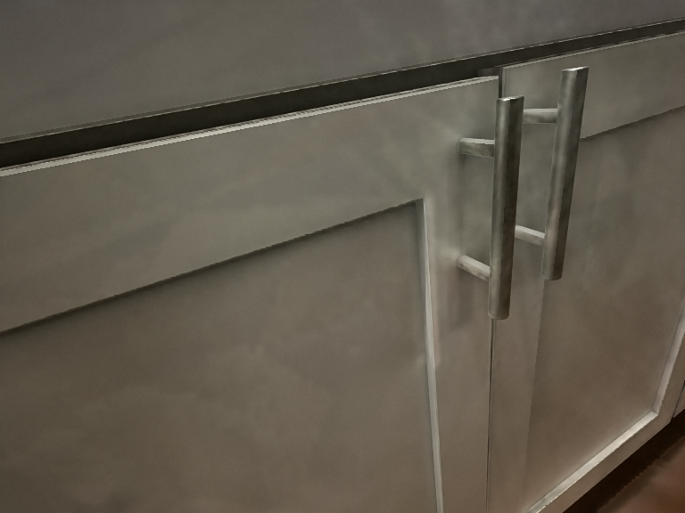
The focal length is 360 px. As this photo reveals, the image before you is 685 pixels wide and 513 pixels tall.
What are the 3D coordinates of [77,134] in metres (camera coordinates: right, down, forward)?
(-0.109, -0.051, 0.149)

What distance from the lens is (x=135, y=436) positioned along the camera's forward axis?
0.189 metres

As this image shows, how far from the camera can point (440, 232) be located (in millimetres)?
224

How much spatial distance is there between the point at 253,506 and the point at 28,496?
12.6cm

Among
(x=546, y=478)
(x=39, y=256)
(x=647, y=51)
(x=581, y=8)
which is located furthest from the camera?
(x=546, y=478)

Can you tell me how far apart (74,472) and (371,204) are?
203mm

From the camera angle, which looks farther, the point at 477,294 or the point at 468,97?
the point at 477,294

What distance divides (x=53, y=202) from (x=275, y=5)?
11.4 centimetres

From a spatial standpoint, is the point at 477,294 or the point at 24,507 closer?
the point at 24,507

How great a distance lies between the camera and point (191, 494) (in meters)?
0.218

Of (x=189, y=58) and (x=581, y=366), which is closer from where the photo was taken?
(x=189, y=58)

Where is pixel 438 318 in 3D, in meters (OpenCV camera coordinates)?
(0.066, 0.043, 0.250)

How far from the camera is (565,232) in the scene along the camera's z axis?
0.726 feet

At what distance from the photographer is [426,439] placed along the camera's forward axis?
0.309 meters

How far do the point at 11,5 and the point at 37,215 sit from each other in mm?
67

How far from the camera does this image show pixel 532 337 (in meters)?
0.320

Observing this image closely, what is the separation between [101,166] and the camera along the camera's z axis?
137 mm

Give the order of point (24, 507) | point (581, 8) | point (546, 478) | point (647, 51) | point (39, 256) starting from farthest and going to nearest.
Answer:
point (546, 478) → point (647, 51) → point (581, 8) → point (24, 507) → point (39, 256)

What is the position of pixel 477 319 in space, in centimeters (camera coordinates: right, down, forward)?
(10.1, 4.7, 27.0)

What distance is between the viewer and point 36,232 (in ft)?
0.441

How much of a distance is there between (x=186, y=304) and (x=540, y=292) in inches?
10.73

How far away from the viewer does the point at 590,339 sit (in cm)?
39.1

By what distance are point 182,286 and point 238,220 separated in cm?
4.3
